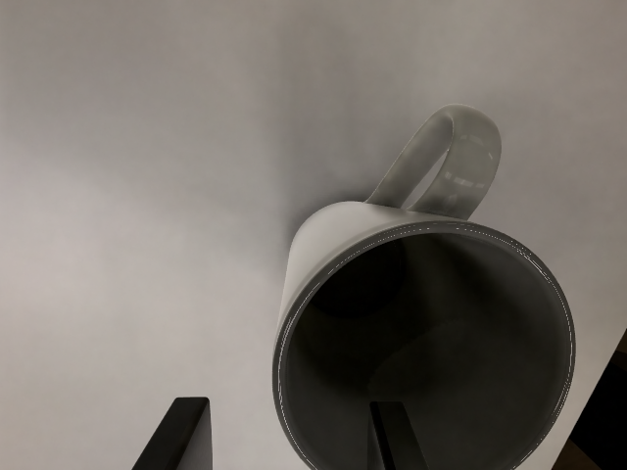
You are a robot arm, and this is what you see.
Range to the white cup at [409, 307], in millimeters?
around 204 mm

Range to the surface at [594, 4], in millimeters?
around 219 mm

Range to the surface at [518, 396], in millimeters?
around 124 mm

